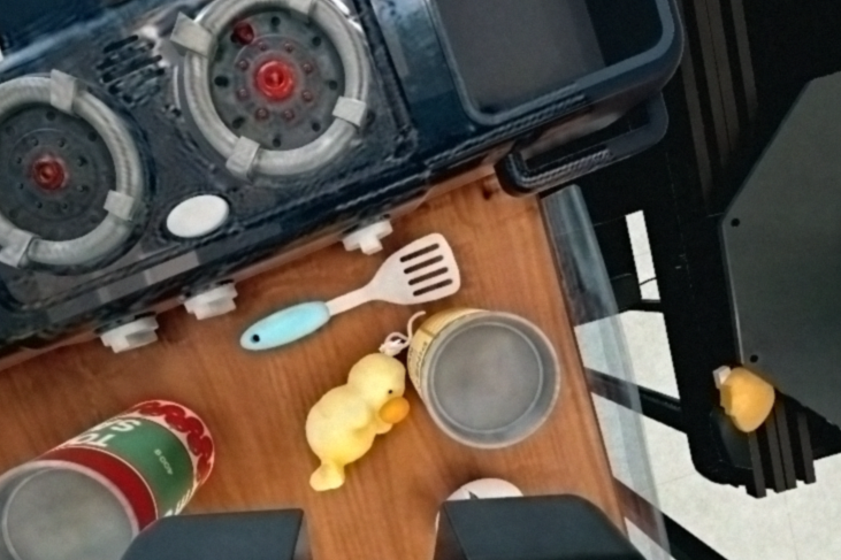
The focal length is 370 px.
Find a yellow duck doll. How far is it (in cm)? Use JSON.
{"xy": [338, 421], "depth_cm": 19.1}
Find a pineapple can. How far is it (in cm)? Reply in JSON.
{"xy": [510, 371], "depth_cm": 18.0}
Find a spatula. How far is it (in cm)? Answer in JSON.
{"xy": [280, 331], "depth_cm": 21.4}
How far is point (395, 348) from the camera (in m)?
0.207
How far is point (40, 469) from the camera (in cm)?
15.3
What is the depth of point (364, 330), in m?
0.225
